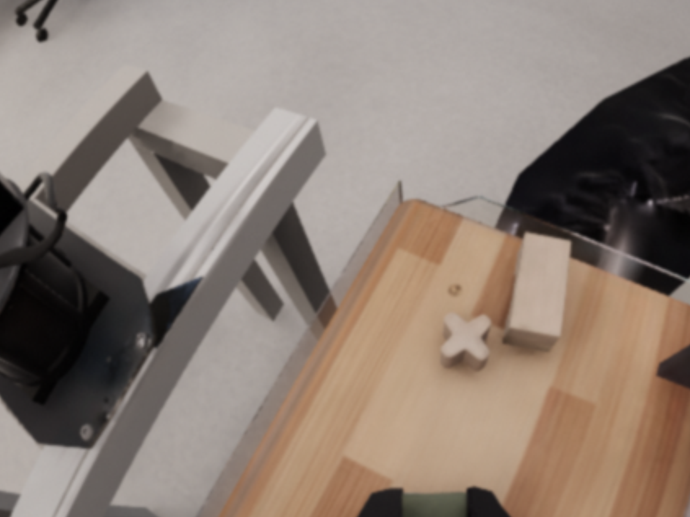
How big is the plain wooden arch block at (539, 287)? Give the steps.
Real span ~ 6.6 cm
Edge pixels: (529, 348), (549, 236)
Span in the image = sqrt((549 - 529)**2 + (348 - 236)**2) = 114 px
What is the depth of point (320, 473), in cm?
23.0
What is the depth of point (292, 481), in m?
0.228
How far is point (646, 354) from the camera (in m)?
0.260
